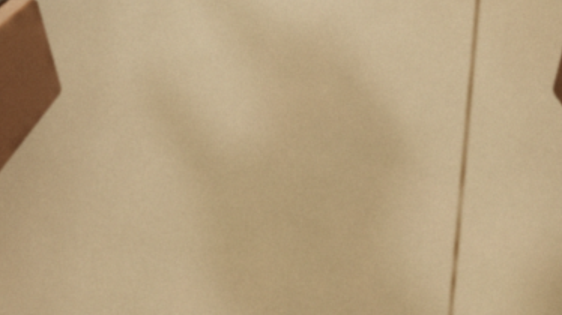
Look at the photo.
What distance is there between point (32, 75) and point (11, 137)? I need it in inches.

0.4

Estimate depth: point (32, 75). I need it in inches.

3.1

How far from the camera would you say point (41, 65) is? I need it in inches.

3.2

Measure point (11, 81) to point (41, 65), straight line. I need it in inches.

0.3

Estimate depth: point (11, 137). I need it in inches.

2.9

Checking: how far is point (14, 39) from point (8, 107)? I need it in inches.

0.3

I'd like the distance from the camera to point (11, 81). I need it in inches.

2.9

